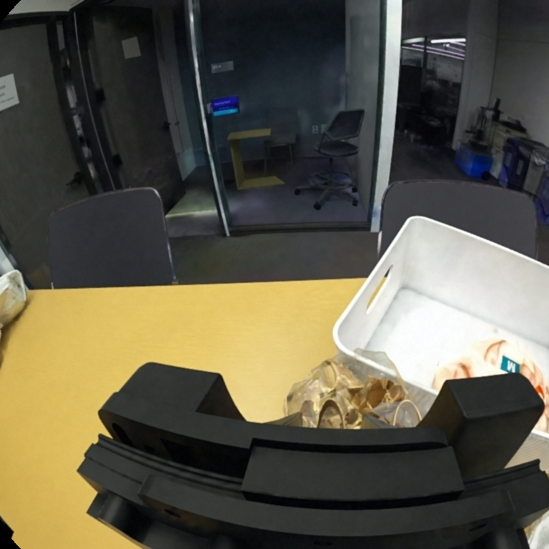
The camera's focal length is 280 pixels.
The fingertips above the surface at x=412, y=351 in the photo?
no
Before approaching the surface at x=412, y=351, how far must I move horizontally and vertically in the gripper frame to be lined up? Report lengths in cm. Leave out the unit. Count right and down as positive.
13.0, 14.2
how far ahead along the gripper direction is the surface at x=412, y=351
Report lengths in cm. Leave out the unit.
25.9
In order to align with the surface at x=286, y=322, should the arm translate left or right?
left
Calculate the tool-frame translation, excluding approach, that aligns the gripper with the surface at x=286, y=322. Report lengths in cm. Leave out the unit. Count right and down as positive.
-8.6, 12.2
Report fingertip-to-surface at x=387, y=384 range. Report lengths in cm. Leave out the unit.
5.9
